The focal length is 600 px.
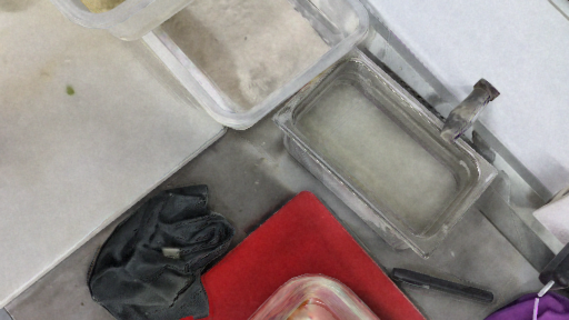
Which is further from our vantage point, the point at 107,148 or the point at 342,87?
the point at 342,87

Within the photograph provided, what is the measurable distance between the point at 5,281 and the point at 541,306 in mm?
683

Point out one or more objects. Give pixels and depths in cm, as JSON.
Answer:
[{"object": "dark cloth", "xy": [158, 235], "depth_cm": 76.5}]

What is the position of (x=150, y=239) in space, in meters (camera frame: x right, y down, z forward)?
(-0.169, 0.100, 0.762)

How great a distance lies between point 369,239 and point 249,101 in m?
0.250

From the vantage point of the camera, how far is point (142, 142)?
0.803 meters

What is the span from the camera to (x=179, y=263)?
2.468 ft

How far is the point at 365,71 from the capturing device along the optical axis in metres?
0.809

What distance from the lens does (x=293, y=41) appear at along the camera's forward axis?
2.891 ft

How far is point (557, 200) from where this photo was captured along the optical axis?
0.707 metres

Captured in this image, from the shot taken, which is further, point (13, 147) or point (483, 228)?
point (483, 228)

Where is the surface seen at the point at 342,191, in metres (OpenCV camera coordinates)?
(0.078, 0.042, 0.802)

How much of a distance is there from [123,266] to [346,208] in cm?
30.6

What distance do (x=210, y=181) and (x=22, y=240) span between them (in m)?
0.245

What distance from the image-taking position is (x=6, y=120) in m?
0.783

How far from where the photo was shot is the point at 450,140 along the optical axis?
2.437ft

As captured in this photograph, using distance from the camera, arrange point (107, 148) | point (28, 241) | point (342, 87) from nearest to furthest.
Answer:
point (28, 241)
point (107, 148)
point (342, 87)

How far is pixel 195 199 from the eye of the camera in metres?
0.788
